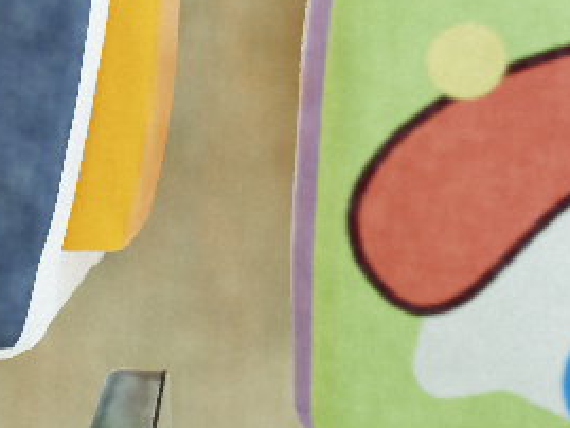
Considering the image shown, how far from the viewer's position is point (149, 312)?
0.265 metres

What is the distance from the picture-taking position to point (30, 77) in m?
0.178

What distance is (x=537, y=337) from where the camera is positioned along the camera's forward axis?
180mm

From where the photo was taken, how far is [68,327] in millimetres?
265

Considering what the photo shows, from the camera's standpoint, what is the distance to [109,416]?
14.0 cm

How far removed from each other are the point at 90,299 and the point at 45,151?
0.088 m

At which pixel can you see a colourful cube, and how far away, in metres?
[505,187], 0.177 metres

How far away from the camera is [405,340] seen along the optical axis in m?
0.182

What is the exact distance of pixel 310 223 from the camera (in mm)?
185

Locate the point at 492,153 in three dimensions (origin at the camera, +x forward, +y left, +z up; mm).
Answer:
(177, -26, 8)

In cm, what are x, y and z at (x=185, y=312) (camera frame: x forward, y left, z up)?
(26.4, 1.9, -1.9)

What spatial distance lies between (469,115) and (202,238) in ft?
0.314

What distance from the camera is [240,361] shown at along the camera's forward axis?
0.871 ft
